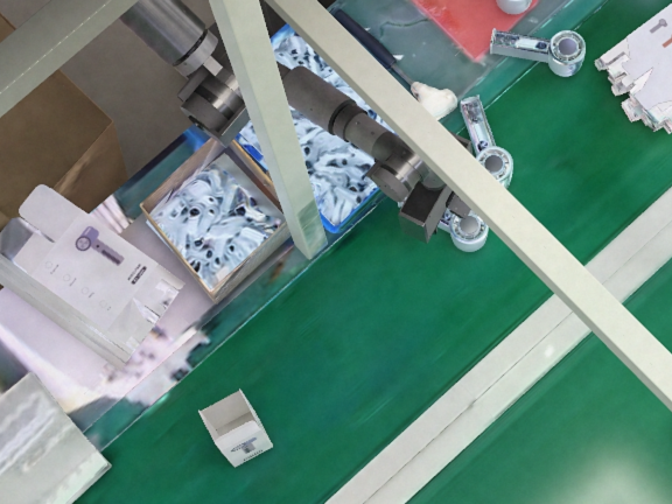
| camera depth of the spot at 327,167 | 2.68 meters |
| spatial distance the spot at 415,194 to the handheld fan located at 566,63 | 0.38 meters |
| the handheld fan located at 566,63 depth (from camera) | 2.68 meters |
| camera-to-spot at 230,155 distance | 2.73 meters |
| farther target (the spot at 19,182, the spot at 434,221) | the spot at 19,182 |
